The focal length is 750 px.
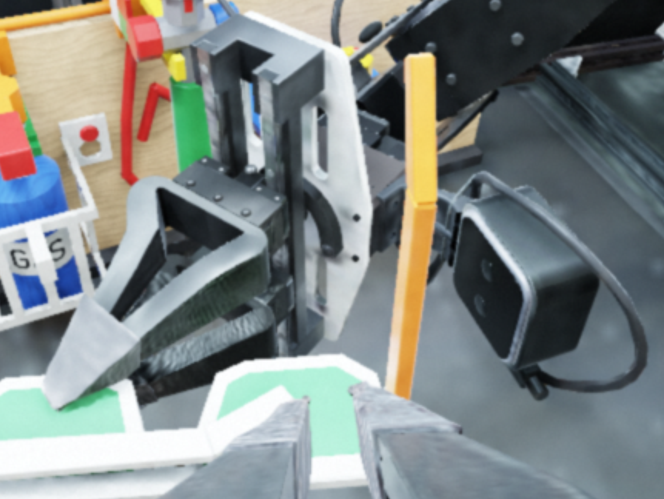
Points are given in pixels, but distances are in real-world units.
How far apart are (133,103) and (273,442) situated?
0.369 metres

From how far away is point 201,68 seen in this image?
0.755 feet

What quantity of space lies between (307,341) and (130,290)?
0.103m

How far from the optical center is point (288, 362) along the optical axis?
0.767 feet

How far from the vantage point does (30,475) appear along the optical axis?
0.201 metres

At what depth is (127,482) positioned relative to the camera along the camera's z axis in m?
0.207

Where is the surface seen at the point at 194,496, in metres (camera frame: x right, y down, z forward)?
(-0.018, 0.032, 0.096)

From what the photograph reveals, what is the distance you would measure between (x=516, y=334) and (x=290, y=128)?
0.319 feet

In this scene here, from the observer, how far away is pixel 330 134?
0.247 meters

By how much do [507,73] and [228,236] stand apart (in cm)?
15.2

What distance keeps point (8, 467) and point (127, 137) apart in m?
0.292

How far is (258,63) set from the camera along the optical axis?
0.229 m

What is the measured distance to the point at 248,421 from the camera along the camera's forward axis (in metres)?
0.210

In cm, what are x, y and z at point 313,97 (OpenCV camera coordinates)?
(-0.6, -4.7, 23.2)

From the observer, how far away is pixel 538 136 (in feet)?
2.178

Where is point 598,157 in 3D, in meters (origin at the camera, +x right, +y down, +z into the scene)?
(0.226, -0.078, 0.647)

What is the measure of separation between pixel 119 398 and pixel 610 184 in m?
0.502

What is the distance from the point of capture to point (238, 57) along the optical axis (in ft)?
0.761
